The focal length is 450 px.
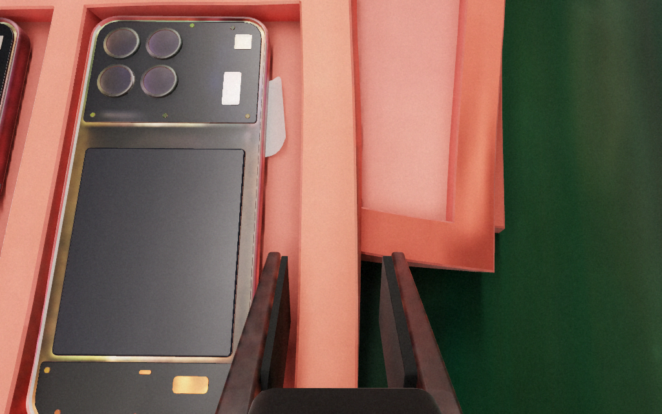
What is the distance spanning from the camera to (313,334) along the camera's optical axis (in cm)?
15.3

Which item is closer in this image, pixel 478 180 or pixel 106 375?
pixel 106 375

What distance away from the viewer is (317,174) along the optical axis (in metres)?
0.170

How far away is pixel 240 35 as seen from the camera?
0.636ft

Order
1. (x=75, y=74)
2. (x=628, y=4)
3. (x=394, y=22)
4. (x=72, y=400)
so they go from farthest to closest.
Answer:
1. (x=628, y=4)
2. (x=394, y=22)
3. (x=75, y=74)
4. (x=72, y=400)

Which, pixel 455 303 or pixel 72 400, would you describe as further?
pixel 455 303

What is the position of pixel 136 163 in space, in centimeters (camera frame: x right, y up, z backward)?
(-7.7, 1.7, -17.8)

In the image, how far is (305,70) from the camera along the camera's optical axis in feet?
0.600

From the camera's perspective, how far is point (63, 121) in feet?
0.587

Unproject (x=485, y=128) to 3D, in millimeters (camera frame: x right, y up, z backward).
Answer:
(71, 36, -207)

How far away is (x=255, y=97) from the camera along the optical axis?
0.611ft

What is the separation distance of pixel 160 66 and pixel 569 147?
0.734 feet

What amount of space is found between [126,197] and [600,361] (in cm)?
23.9

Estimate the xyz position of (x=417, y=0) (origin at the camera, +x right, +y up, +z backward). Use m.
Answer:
(0.046, 0.110, -0.241)

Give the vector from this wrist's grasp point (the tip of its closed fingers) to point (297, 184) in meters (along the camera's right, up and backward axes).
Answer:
(-0.016, 0.038, -0.027)

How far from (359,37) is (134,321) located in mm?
172

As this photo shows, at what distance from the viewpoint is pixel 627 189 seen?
0.838 ft

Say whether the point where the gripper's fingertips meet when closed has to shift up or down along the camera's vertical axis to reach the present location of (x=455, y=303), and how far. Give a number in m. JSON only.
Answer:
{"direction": "down", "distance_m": 0.022}

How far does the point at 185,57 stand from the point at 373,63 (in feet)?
0.306

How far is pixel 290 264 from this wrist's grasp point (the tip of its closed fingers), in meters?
0.026

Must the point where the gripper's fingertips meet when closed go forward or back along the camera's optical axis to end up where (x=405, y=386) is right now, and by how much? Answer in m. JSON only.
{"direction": "back", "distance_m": 0.051}

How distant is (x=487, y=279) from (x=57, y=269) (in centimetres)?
20.0

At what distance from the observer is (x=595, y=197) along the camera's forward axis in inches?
10.01

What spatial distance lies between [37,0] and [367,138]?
0.157 m

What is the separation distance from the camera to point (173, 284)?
6.52 inches

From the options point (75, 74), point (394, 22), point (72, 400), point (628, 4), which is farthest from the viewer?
point (628, 4)

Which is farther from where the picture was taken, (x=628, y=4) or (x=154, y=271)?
(x=628, y=4)
